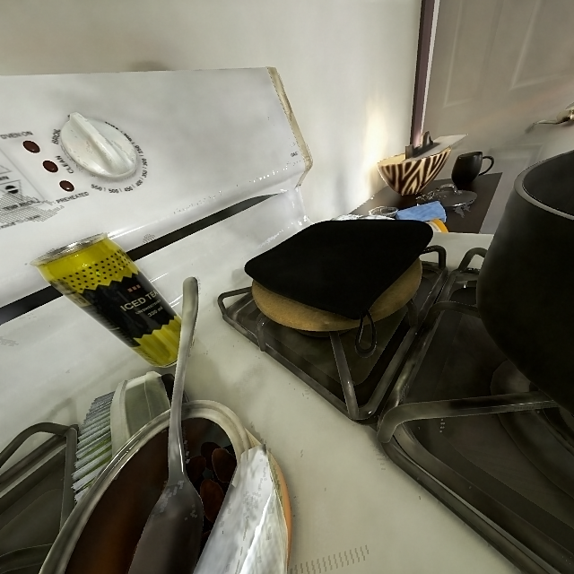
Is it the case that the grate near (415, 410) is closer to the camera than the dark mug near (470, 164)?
yes

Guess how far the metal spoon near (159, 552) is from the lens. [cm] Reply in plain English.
From the viewpoint of this photo, the metal spoon near (159, 552) is 8.1 cm away.

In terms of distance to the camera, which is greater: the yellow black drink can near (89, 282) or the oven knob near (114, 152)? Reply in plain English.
Checking the yellow black drink can near (89, 282) against the oven knob near (114, 152), the farther from the camera turns out to be the oven knob.

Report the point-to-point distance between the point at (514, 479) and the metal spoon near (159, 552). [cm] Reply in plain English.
The distance separating the point at (514, 479) and the metal spoon near (159, 552) is roughly 18.9 cm.

